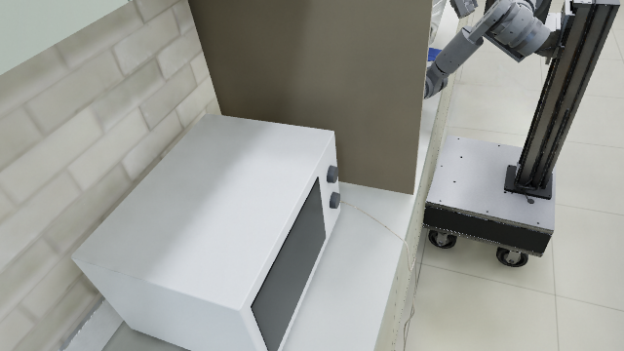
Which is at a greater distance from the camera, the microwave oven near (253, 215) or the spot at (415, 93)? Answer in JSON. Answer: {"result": "spot at (415, 93)"}
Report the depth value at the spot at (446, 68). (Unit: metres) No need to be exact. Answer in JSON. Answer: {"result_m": 1.19}
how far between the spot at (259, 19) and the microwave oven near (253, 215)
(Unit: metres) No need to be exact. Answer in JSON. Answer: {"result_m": 0.48}
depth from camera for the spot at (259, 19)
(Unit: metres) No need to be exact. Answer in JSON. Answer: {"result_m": 0.95}
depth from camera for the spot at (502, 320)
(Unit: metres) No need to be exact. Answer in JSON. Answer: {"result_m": 1.79}
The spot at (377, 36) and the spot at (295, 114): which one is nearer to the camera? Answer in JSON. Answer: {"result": "spot at (377, 36)"}
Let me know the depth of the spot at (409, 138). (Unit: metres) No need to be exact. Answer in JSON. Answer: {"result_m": 1.03}
